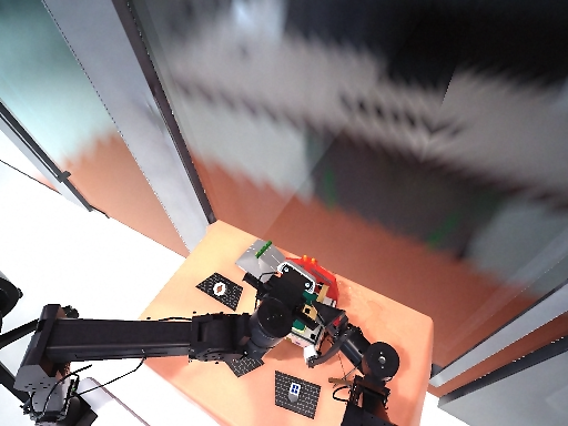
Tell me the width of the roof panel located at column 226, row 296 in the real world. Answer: 7.0 cm
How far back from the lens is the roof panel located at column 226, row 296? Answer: 91.0 cm
